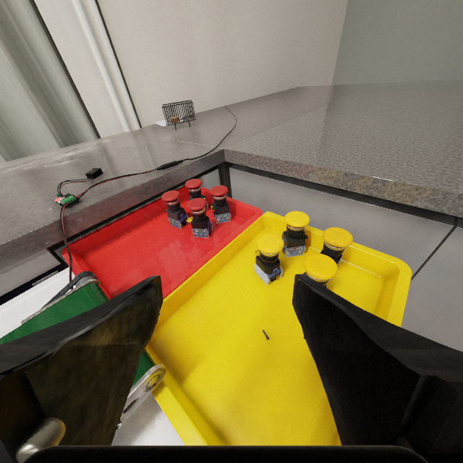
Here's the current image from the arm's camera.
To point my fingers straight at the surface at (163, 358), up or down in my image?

Nudge it down.

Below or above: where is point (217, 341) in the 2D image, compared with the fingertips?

In the 2D image, point (217, 341) is below the fingertips.

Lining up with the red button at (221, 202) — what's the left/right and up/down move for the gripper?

The offset is 21 mm left and 1 mm up.

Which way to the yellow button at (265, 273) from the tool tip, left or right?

The yellow button at (265, 273)? right.

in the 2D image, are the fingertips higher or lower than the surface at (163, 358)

The fingertips are higher in the 2D image.

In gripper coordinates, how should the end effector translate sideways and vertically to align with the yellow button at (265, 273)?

The alignment correction needed for the yellow button at (265, 273) in the tool frame is 51 mm right and 81 mm down.

